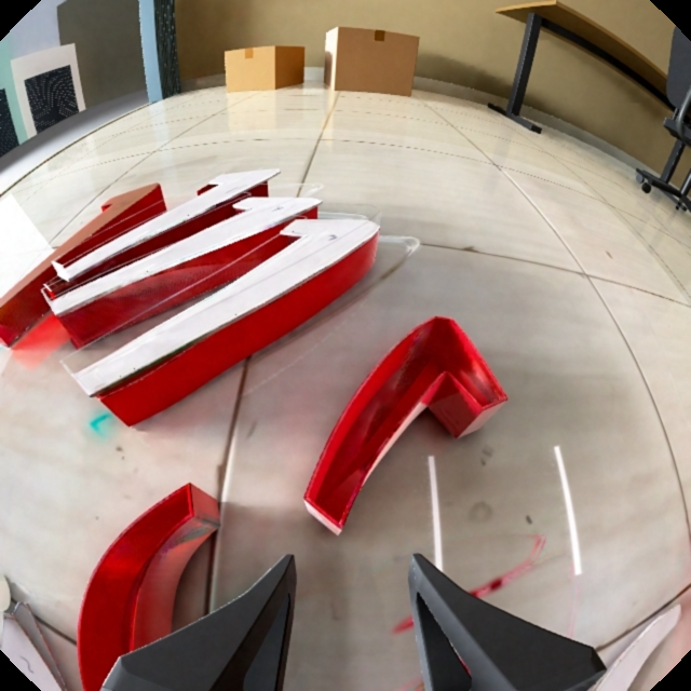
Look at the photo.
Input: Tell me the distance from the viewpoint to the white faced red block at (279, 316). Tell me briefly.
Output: It's 21.8 cm away.
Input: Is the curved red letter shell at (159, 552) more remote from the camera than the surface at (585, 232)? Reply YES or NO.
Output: NO
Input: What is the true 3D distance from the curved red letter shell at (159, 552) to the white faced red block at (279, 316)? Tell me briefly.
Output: Around 16.5 cm, point to point.
